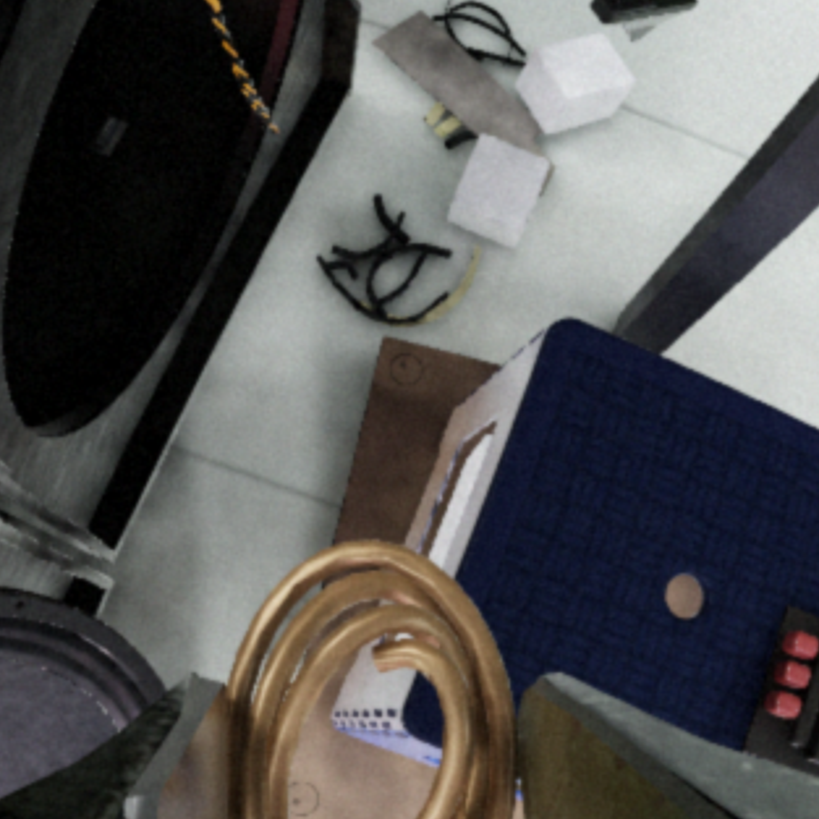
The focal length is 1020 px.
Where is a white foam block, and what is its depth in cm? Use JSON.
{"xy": [490, 192], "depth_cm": 86.8}
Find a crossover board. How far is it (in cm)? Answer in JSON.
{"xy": [801, 689], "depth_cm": 50.6}
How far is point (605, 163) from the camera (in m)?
0.95
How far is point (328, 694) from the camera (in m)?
0.78
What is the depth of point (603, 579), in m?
0.52
